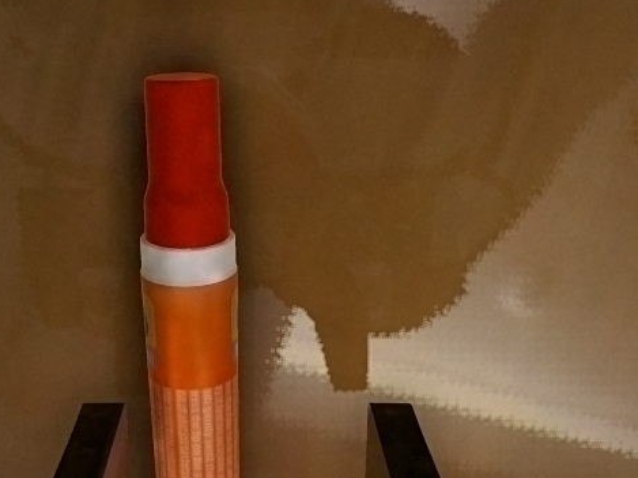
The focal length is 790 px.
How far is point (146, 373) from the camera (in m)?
0.156
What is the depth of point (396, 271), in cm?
15.1
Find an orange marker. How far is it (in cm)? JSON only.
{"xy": [185, 454], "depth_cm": 14.3}
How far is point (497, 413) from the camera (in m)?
0.161
